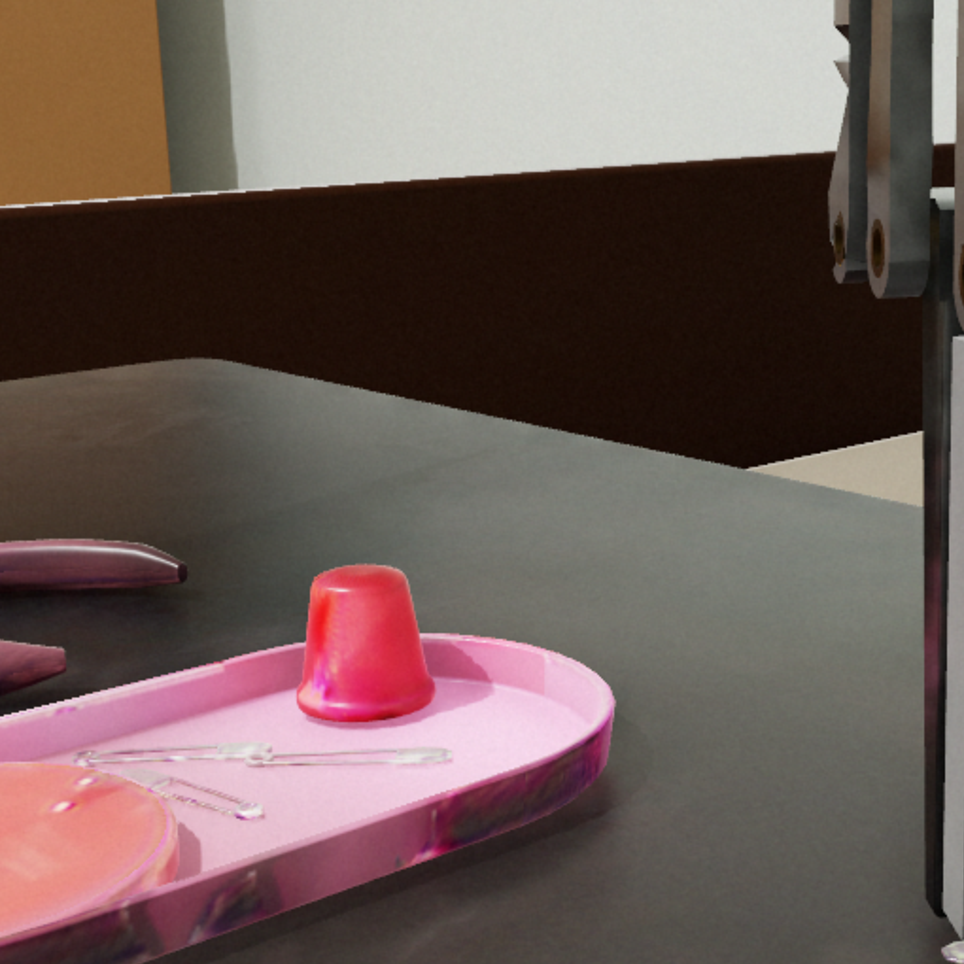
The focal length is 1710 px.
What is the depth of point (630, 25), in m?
1.682
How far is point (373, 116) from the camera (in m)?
2.074
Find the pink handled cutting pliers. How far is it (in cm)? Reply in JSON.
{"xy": [150, 569], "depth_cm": 32.0}
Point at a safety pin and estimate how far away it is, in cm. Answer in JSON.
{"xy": [157, 779], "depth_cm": 22.6}
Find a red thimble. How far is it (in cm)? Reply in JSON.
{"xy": [356, 643], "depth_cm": 24.3}
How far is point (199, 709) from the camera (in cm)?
25.2
